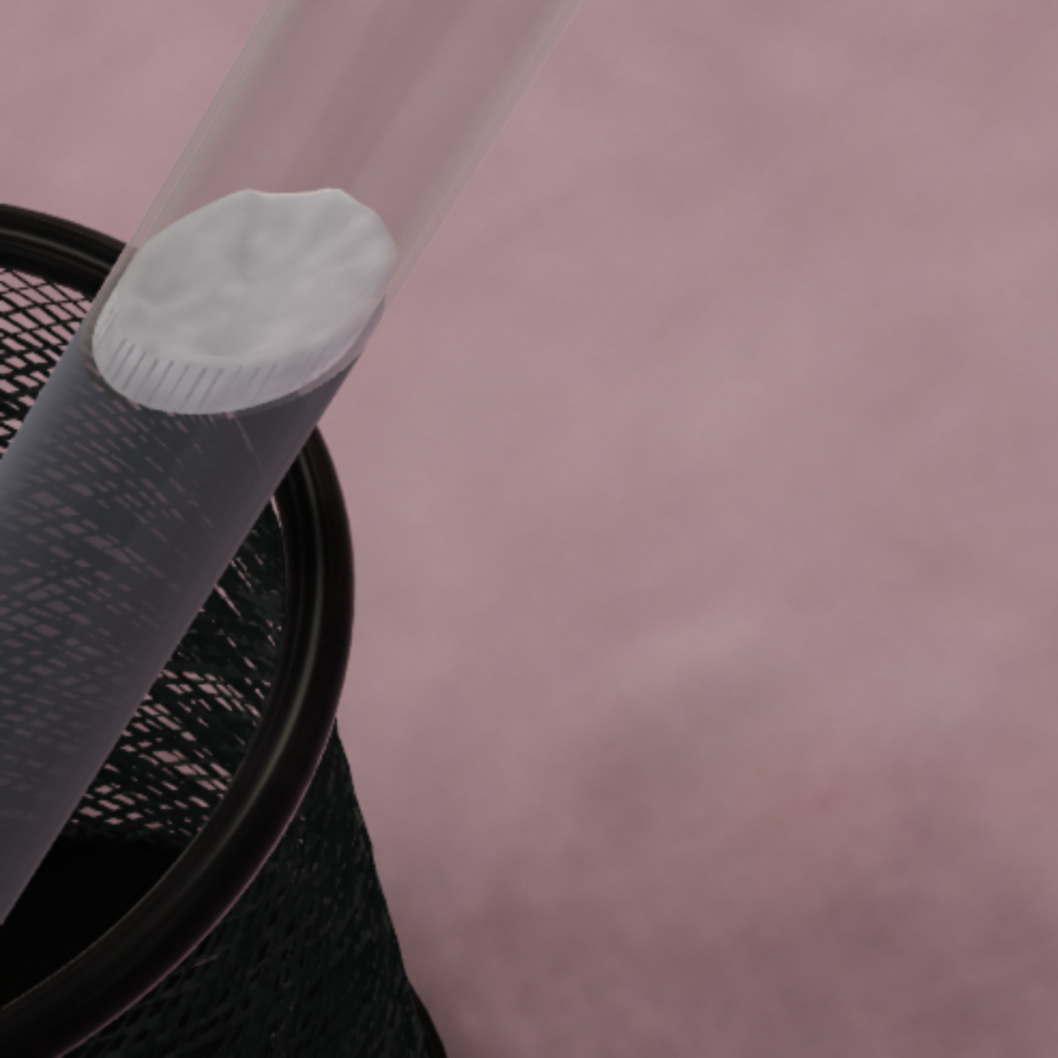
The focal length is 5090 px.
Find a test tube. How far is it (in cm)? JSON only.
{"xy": [209, 380], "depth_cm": 37.9}
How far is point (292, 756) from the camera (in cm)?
38.4
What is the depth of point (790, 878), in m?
0.486
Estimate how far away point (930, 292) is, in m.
0.533
